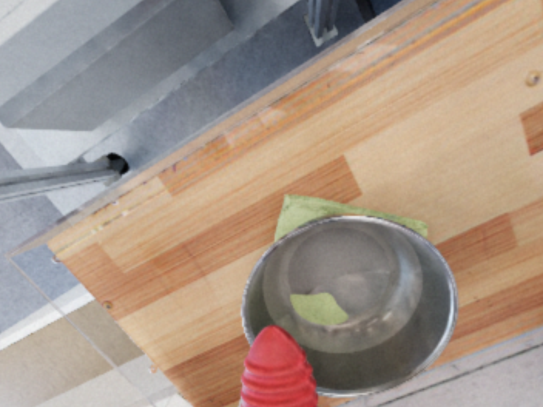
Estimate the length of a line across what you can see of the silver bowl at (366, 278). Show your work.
Real span ≈ 12.2 cm
Edge pixels: (272, 245), (434, 360)
Span in pixels = √((434 − 272)² + (360 − 245)²) = 199 px
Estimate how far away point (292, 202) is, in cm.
17.6
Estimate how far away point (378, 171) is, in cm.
17.6
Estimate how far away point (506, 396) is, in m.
0.185
